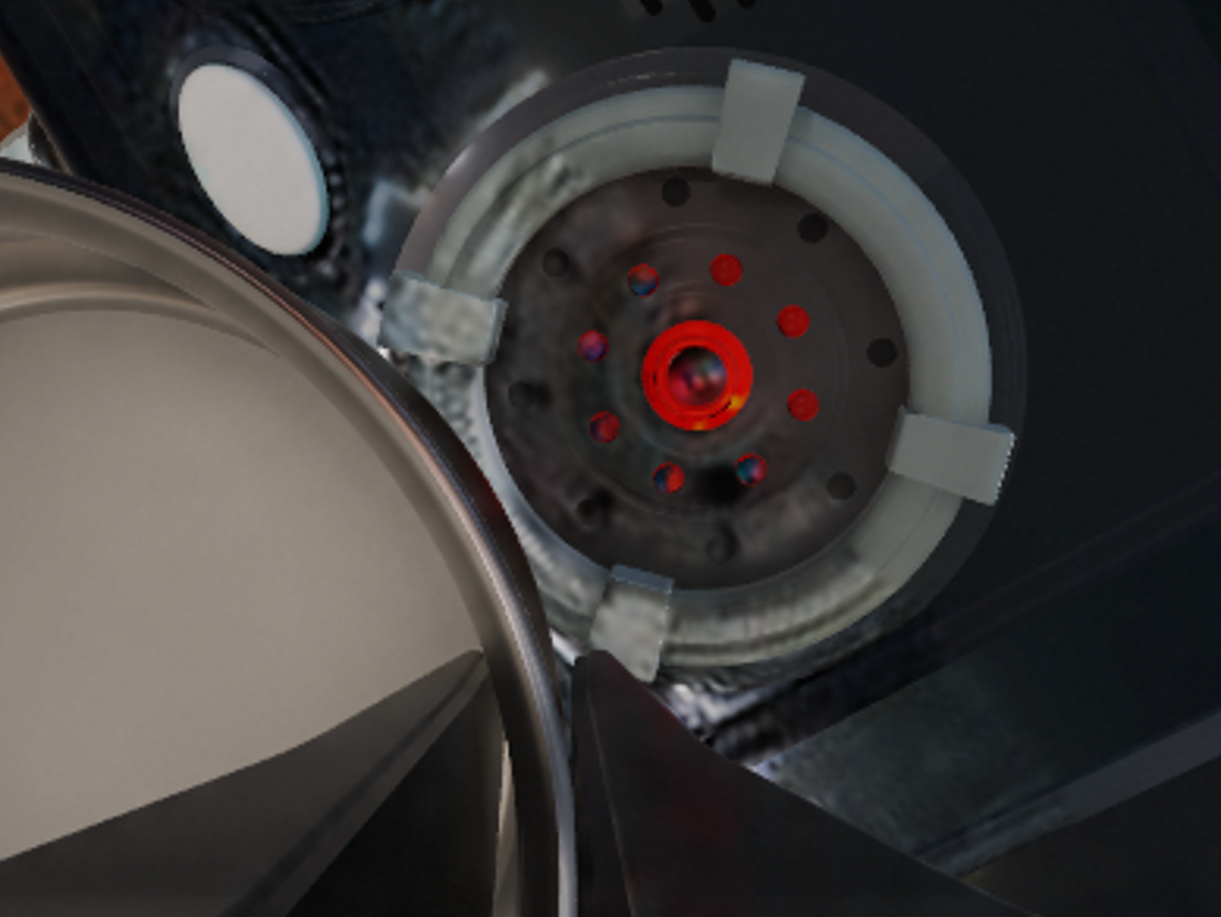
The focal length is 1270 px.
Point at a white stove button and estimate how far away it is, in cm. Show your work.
Position in the image: (274, 180)
Edges: (207, 66), (301, 254)
Apparent size = √((301 − 207)² + (254 − 66)²) = 210 px
Real size ≈ 3.0 cm
Depth = focal length × real size / apparent size = 1270 × 3.0 / 210 = 18.1 cm
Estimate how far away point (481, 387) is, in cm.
18.2
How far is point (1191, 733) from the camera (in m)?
0.174
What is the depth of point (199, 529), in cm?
11.6
